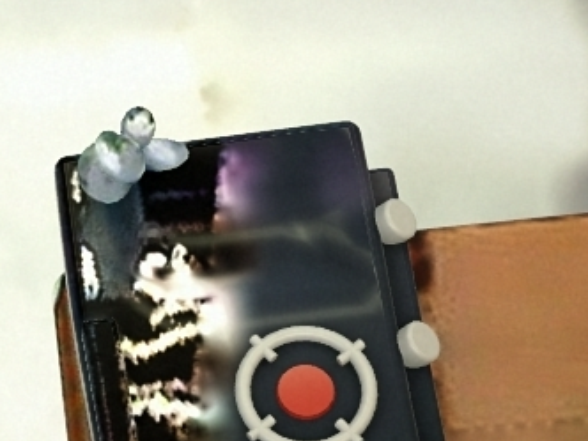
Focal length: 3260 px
* **3D dist the surface at (402, 356) to the surface at (105, 286):** 18 cm
* **distance camera to the surface at (390, 224):** 190 cm
* **the surface at (390, 224) → the surface at (337, 298) length:** 6 cm
